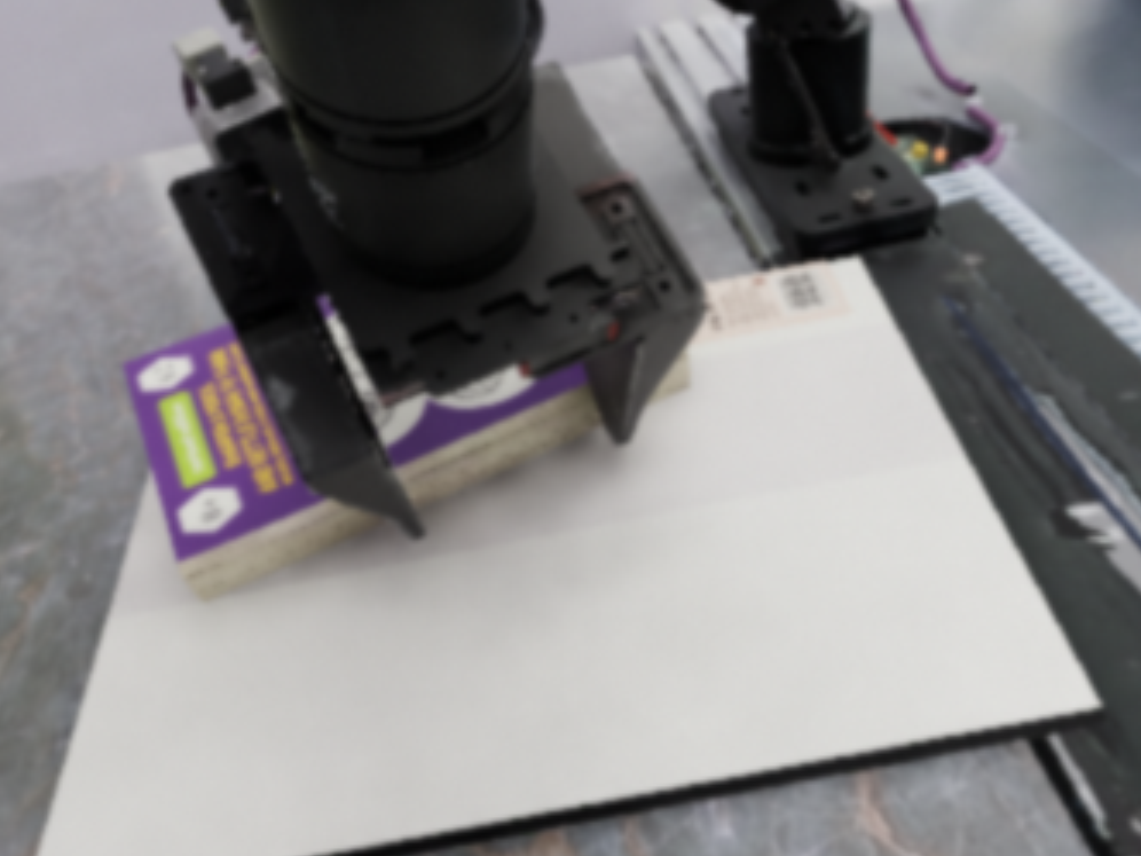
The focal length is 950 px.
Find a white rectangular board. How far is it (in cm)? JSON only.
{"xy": [500, 654], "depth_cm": 30.2}
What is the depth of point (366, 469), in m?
0.268
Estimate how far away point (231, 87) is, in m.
0.448
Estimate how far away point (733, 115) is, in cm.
55.2
